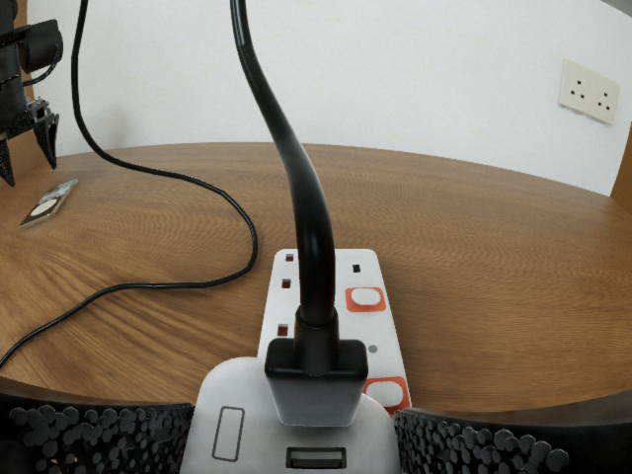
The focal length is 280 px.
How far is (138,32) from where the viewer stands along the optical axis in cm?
40.9

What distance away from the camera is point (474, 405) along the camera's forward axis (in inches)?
4.29

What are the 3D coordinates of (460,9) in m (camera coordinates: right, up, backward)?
(0.222, 0.349, -0.288)

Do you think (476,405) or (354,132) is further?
(354,132)

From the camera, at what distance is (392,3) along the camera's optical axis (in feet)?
1.030

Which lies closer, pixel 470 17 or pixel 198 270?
pixel 198 270

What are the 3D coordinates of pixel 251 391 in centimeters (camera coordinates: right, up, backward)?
(-1.6, -3.8, -6.0)

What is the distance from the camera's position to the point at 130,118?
0.538 m

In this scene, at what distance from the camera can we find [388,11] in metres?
0.324

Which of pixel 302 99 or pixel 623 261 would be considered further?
pixel 302 99

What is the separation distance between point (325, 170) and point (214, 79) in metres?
0.305

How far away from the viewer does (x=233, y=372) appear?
65 mm

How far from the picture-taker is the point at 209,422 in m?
0.052

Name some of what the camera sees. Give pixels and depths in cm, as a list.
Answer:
- phone (58, 194): 34.2 cm
- large black plug (304, 377): 3.9 cm
- black charger cable (318, 252): 3.0 cm

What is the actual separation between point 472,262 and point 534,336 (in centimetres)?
8.2

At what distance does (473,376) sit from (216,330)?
0.150m

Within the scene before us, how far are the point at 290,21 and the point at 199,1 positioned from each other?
0.195 metres

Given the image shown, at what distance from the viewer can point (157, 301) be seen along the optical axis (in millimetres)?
172
